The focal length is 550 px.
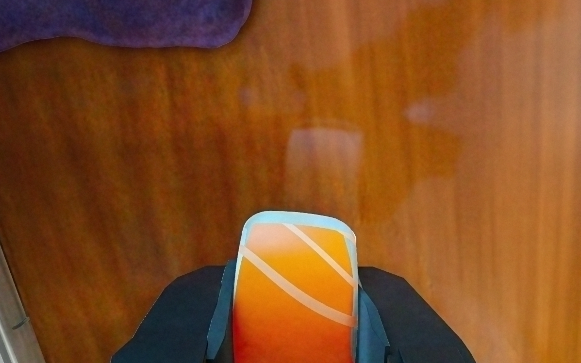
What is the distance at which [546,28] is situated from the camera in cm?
14.2

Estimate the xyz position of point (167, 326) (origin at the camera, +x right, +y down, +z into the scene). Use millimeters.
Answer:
(-24, 29, 108)

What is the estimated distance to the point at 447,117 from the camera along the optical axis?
15.4cm

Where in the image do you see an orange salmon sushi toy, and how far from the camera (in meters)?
(302,333), 0.118 meters

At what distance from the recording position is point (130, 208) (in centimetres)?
17.9

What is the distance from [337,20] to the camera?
0.487 ft

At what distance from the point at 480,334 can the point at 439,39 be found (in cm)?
9.6

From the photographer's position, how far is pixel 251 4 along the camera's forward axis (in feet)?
0.492

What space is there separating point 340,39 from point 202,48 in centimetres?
3.9

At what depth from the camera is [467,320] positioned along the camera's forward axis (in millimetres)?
177

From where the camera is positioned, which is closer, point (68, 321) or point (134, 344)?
point (134, 344)

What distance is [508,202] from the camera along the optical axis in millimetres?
161

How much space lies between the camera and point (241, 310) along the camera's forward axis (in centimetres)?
11.9

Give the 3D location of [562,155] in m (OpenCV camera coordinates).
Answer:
(0.076, -0.007, 0.153)

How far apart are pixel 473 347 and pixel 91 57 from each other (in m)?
0.152

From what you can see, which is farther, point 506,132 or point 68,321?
point 68,321

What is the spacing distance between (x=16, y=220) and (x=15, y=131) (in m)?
0.032
